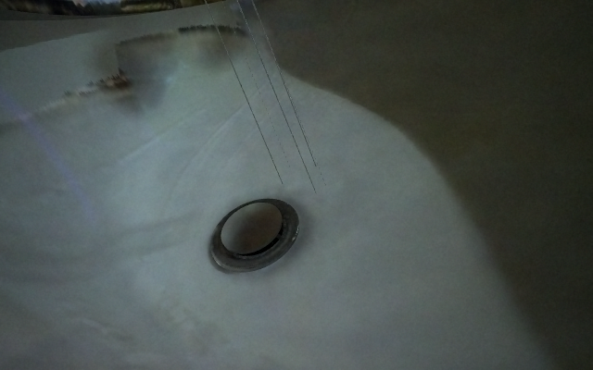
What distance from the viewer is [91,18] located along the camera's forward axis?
0.199 meters

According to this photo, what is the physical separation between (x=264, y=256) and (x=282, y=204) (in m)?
0.041

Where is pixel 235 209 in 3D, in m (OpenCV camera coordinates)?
(-0.043, 0.017, 0.157)

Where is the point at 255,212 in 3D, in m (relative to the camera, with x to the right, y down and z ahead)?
(-0.026, 0.017, 0.142)

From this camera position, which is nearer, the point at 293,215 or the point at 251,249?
the point at 251,249

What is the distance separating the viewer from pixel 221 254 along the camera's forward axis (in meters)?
0.128

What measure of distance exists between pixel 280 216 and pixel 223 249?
0.126 feet

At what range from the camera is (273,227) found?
129 mm

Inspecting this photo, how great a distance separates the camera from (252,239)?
0.125 metres

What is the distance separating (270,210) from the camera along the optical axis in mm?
141

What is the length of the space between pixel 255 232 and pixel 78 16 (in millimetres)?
232

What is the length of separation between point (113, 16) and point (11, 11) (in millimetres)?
103

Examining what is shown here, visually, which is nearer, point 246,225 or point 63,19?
point 246,225

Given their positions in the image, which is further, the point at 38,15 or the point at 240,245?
the point at 38,15

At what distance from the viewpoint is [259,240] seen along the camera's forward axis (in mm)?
124

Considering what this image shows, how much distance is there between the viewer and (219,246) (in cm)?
13.3

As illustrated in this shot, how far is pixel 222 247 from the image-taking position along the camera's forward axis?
5.24 inches
